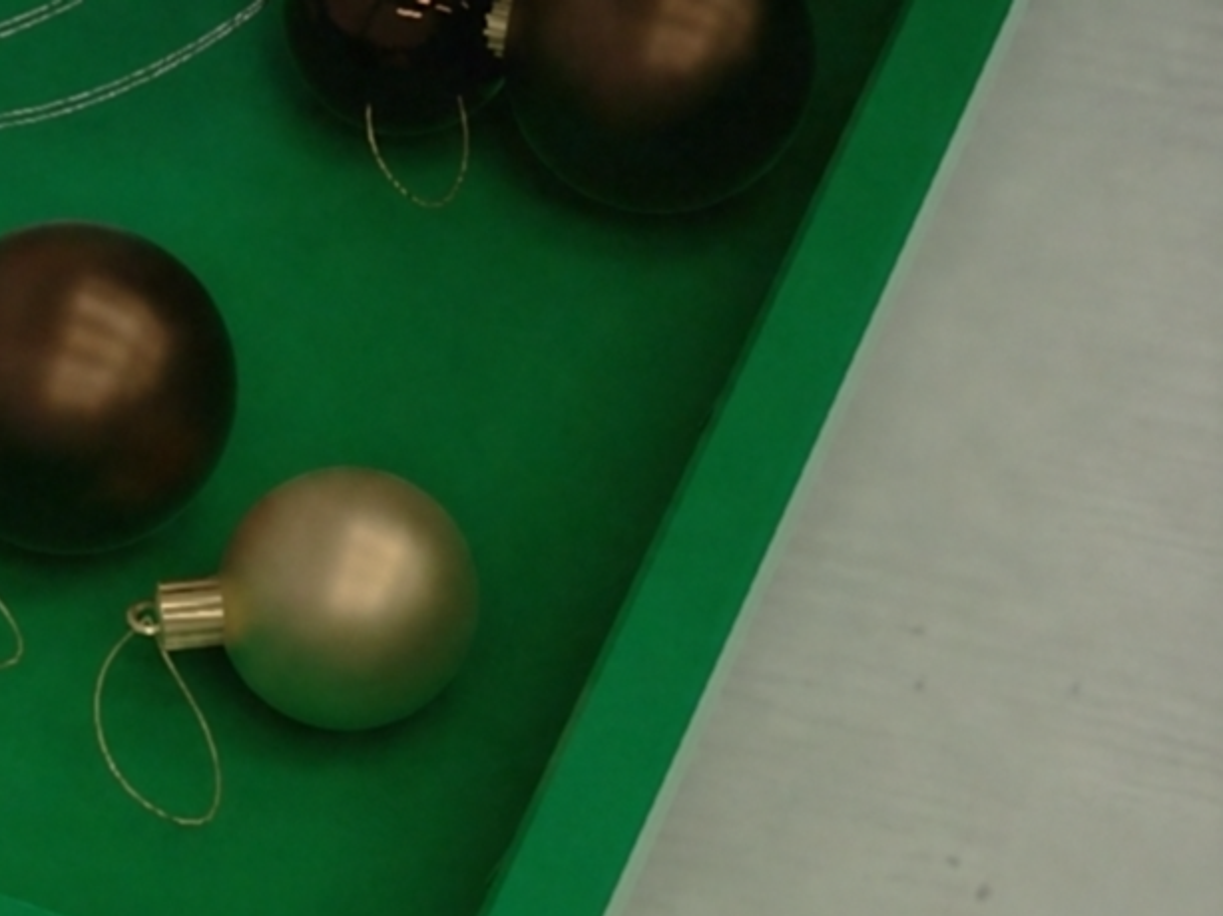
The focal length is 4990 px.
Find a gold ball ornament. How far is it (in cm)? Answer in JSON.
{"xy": [395, 616], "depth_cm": 57.3}
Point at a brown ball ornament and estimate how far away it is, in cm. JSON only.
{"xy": [50, 363], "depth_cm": 57.7}
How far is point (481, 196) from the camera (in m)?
0.645
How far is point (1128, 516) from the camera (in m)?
0.633
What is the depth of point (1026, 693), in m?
0.616
